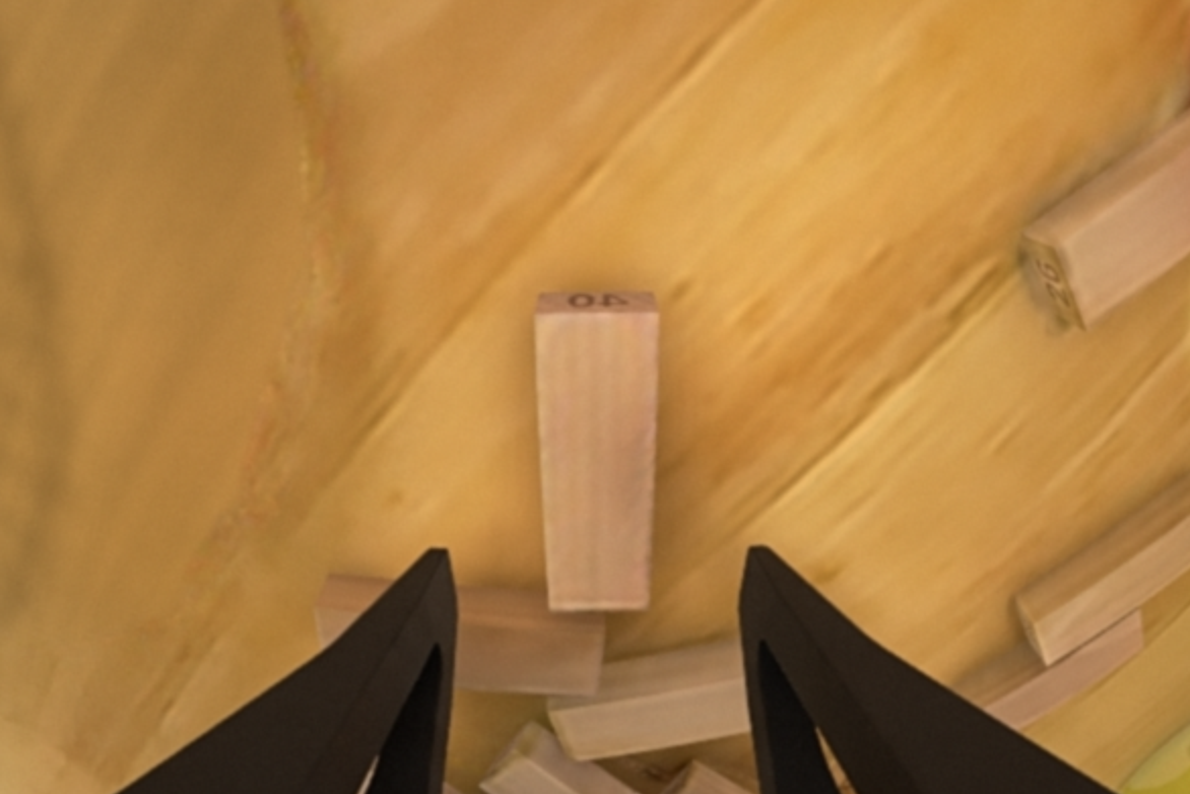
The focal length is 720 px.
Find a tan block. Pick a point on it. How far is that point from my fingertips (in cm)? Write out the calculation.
Where the fingertips would meet: at (598, 577), depth ≈ 11.2 cm
Tan block: at (589, 374), depth ≈ 12.6 cm
Ahead = object depth - fingertip depth = 12.6 - 11.2 = 1.4 cm
Right of the fingertips ≈ -0.2 cm
Down from the fingertips ≈ -3.3 cm
Straight-line distance = √(ahead² + right² + down²) = √(1.4² + (-0.2)² + (-3.3)²) = 3.6 cm
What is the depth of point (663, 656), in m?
0.173
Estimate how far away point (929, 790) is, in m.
0.050
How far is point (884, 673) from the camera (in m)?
0.069
